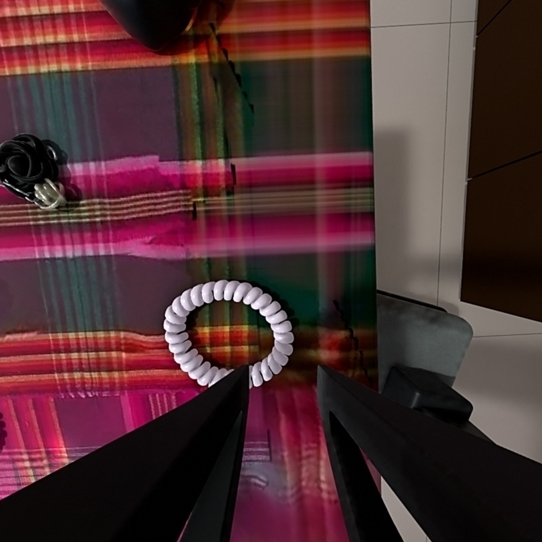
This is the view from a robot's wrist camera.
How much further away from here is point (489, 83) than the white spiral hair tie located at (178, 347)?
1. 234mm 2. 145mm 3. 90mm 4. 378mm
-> 4.
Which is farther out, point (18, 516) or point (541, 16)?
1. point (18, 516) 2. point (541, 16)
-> 2.
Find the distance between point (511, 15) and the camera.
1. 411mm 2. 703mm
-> 1.
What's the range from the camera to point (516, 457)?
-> 20mm
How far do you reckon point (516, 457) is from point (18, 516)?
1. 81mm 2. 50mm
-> 2.
